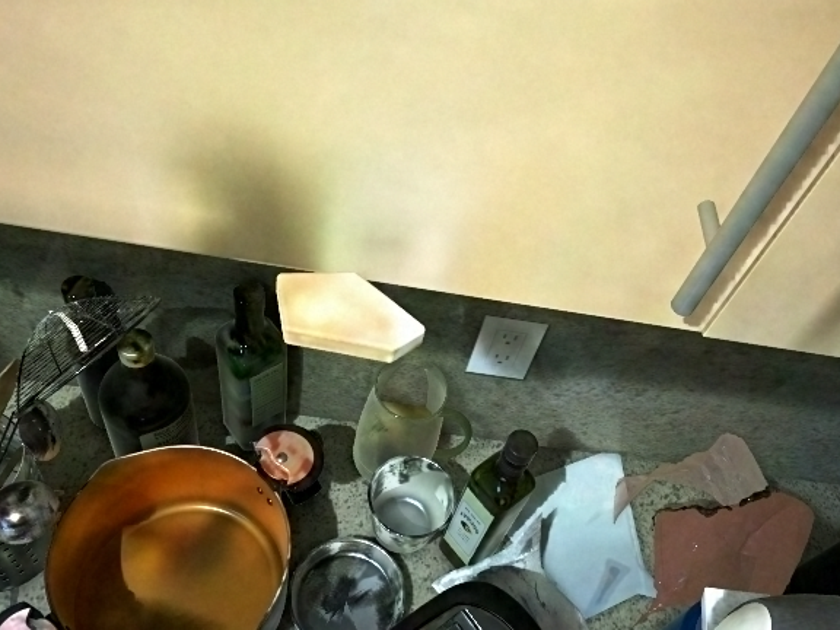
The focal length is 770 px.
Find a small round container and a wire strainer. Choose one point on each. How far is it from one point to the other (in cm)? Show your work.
Small round container: at (411, 493), depth ≈ 96.2 cm
Wire strainer: at (123, 334), depth ≈ 63.0 cm
Difference in the image plane ≈ 29.8 cm
Depth difference = 96.2 - 63.0 = 33.2 cm
Total distance = sqrt(difference in the image plane^2 + depth difference^2) = sqrt(29.8^2 + 33.2^2) = 44.6 cm
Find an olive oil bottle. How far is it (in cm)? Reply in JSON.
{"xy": [498, 479], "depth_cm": 77.1}
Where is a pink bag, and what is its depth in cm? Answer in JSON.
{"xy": [716, 544], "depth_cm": 90.2}
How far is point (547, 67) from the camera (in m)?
0.30
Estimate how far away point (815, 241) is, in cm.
37.0
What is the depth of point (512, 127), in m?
0.32
